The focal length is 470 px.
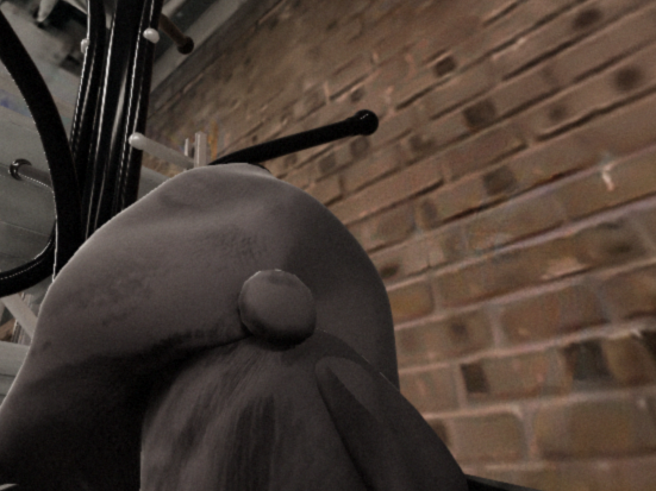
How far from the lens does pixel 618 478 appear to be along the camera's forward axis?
580 millimetres

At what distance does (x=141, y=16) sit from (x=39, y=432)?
314mm

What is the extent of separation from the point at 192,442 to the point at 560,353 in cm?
61.4

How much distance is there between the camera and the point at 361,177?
87.4 cm

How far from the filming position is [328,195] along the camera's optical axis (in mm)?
914

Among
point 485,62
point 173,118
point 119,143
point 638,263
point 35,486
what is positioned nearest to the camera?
point 35,486

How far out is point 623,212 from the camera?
0.623 meters

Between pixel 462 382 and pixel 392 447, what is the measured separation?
0.623m

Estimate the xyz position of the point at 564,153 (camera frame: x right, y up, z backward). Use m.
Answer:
(0.292, 0.128, -0.674)

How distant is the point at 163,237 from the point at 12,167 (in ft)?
1.336

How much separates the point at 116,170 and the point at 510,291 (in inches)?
21.39

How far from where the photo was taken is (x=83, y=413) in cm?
10.0

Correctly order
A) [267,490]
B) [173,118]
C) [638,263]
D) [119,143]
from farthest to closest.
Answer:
[173,118]
[638,263]
[119,143]
[267,490]

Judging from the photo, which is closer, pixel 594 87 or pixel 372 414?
pixel 372 414

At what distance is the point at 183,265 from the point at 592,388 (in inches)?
23.76

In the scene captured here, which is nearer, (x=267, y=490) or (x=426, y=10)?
(x=267, y=490)

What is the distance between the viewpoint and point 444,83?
813 mm

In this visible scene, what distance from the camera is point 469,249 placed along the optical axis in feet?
2.369

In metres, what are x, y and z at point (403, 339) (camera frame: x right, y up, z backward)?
(0.094, -0.124, -0.752)

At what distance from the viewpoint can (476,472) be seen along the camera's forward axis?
2.153 feet

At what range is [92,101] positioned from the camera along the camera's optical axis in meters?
0.286

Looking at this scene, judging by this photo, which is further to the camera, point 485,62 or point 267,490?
point 485,62

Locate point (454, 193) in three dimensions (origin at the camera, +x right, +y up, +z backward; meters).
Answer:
(0.176, 0.088, -0.756)
